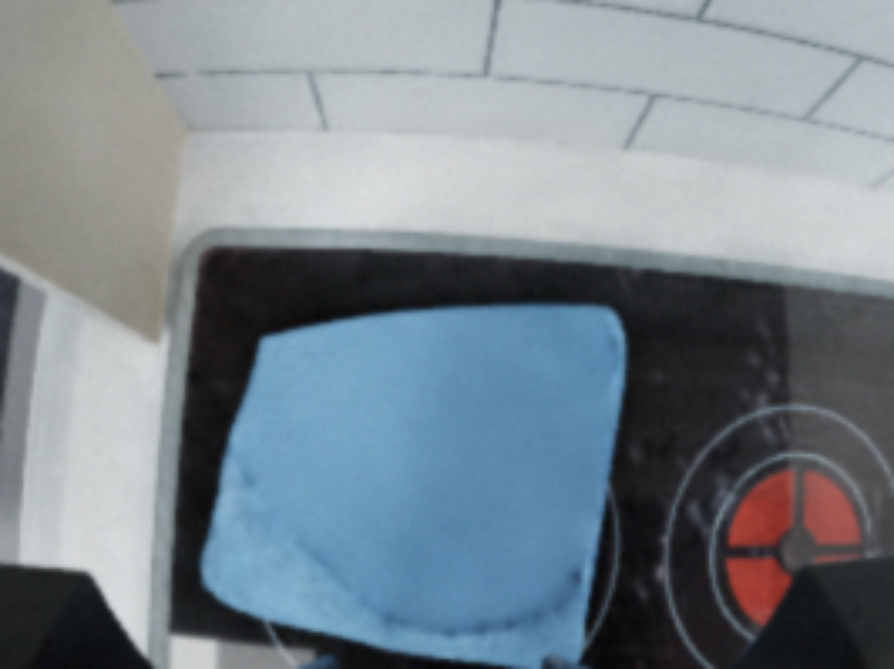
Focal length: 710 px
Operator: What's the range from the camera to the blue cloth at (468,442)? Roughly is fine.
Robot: The z-distance from the camera to the blue cloth at (468,442) is 19 cm.
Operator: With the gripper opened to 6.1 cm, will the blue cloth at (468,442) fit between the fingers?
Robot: no
